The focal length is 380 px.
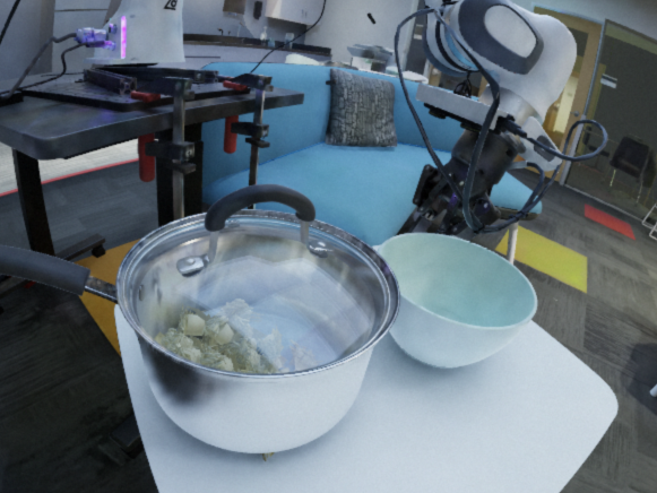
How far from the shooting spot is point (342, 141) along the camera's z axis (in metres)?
1.57

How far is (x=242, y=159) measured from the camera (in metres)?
1.14

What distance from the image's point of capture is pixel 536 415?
267 mm

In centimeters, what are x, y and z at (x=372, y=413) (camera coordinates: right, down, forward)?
(3.3, 12.5, 26.1)

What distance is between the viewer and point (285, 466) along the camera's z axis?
213mm

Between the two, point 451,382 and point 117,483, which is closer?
point 451,382

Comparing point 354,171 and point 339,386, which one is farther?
point 354,171

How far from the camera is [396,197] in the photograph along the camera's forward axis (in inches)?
47.49

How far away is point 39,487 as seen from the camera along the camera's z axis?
21.78 inches

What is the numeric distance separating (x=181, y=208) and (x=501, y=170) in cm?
43.8

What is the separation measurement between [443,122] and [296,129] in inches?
34.72

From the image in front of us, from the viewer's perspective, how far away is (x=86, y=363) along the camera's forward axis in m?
0.91

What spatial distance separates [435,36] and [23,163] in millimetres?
1222

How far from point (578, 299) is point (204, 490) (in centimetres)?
204.2

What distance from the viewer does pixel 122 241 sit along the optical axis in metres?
1.50

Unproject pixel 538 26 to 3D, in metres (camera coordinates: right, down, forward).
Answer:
(0.253, -0.262, 0.346)

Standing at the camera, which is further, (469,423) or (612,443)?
(612,443)
